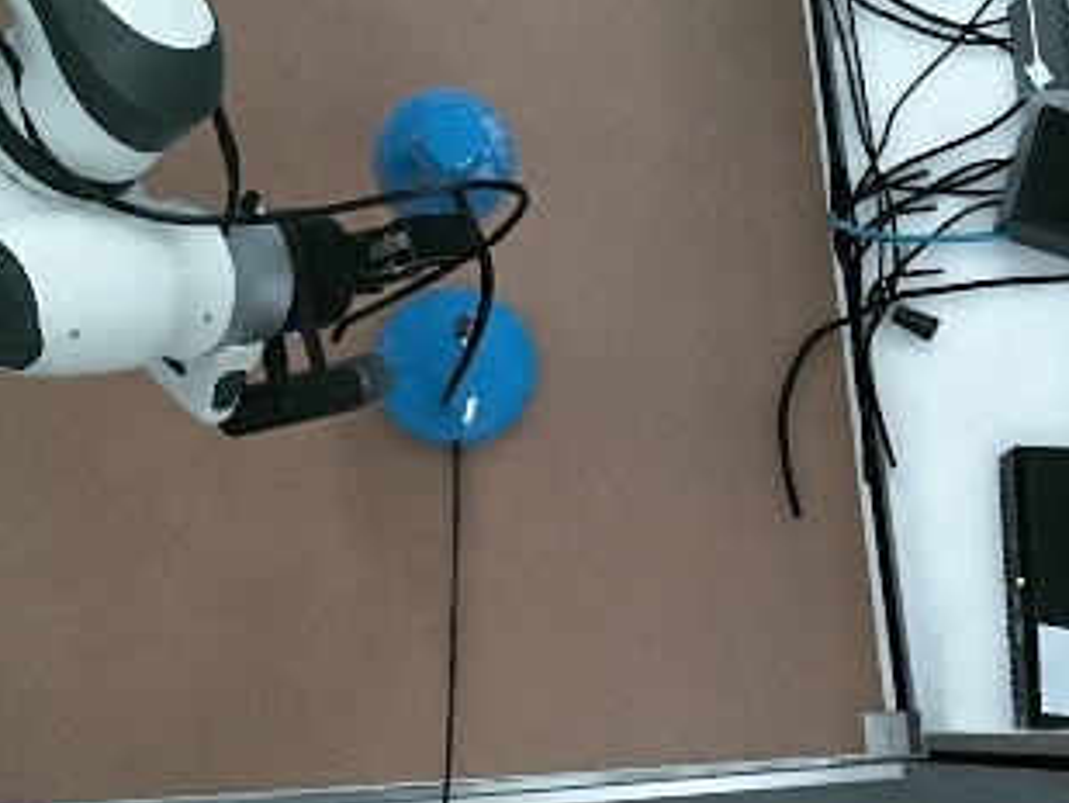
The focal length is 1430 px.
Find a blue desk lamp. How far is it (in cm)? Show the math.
Position in the image: (448, 354)
Edge pixels: (385, 411), (521, 322)
Apparent size = √((521 − 385)² + (411 − 322)²) = 163 px
Real size ≈ 14.8 cm
Distance = focal length × real size ÷ apparent size = 1430 × 14.8 ÷ 163 = 129.8 cm
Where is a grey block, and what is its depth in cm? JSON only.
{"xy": [1053, 22], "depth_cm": 135.6}
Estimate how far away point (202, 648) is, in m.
1.262
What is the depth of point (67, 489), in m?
1.292
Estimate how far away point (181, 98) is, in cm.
69.3
